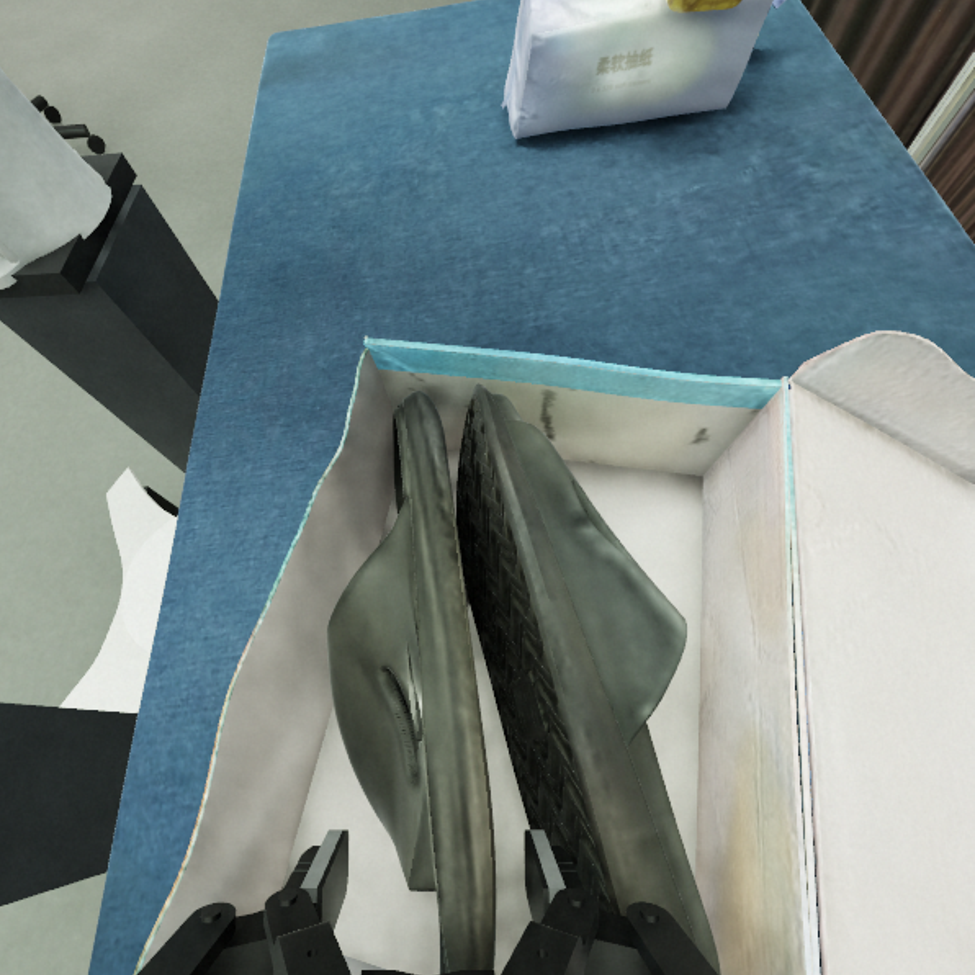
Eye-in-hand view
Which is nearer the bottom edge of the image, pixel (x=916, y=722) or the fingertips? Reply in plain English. The fingertips are closer to the bottom edge than pixel (x=916, y=722).
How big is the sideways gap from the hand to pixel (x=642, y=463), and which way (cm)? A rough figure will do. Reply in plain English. 12 cm to the right, more or less.
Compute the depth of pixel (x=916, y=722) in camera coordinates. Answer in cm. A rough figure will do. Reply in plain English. Estimated at 19 cm.
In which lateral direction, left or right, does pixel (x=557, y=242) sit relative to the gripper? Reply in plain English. From what I can see, right.
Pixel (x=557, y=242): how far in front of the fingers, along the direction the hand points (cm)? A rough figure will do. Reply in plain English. Looks like 19 cm.
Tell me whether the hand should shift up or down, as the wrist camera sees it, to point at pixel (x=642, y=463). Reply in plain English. Up, in the camera frame.
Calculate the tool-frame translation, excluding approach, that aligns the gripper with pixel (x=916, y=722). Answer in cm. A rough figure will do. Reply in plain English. It's 18 cm to the right and 5 cm up in the gripper's frame.
